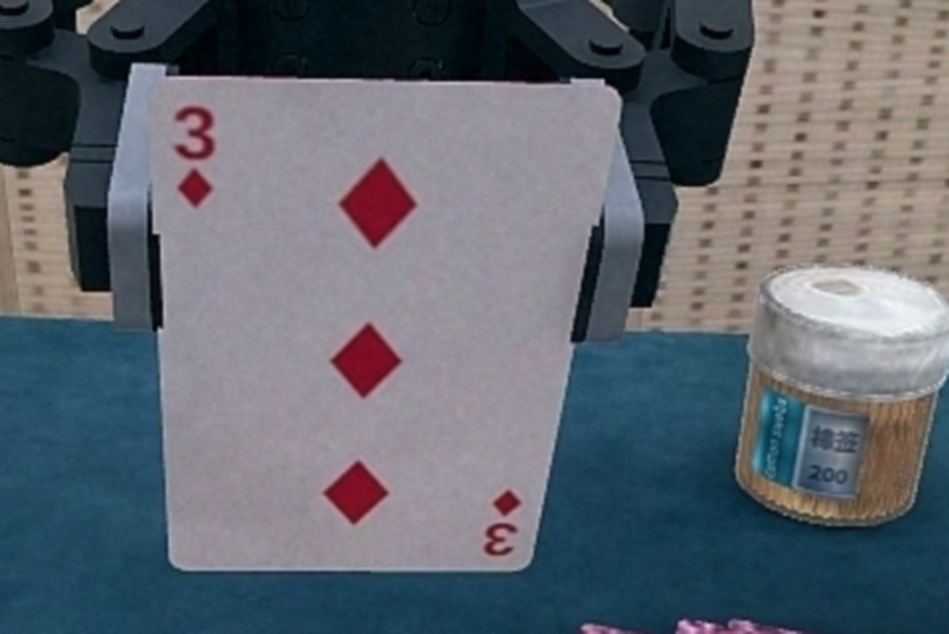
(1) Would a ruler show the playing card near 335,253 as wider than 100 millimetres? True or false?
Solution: false
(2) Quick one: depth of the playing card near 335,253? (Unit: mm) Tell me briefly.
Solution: The camera is 192 millimetres from the playing card near 335,253.
